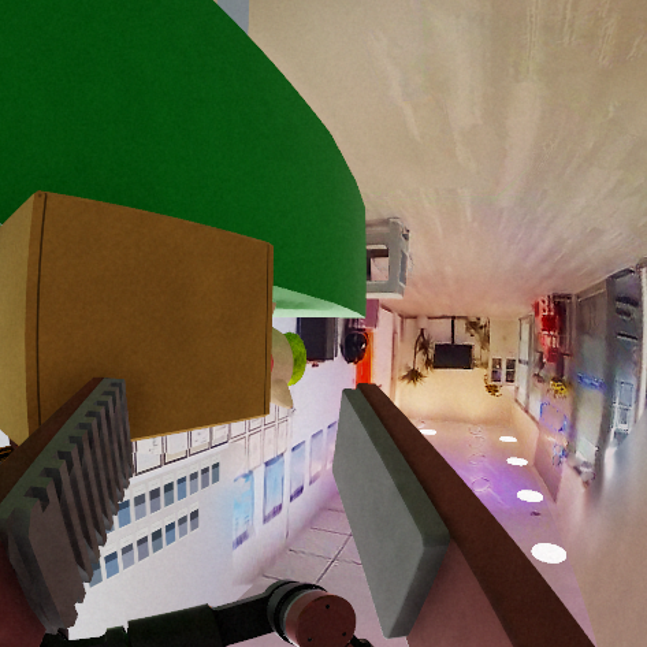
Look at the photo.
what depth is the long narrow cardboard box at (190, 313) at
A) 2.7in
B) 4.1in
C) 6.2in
B
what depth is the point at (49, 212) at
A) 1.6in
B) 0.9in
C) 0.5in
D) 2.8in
D
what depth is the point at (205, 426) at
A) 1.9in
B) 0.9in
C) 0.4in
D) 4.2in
D
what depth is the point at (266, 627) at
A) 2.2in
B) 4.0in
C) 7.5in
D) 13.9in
D
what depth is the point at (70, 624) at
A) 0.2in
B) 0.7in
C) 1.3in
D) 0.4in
C
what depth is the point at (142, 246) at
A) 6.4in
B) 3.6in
B
